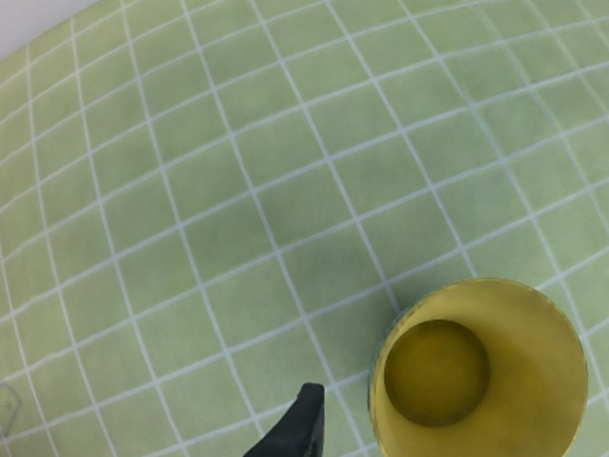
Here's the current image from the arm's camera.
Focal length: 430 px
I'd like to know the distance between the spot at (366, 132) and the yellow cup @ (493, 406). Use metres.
roughly 0.168 m
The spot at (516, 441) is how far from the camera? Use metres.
roughly 0.136 m
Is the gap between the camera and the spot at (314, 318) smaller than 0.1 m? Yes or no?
no
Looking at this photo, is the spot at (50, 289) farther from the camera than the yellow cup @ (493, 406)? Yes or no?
yes
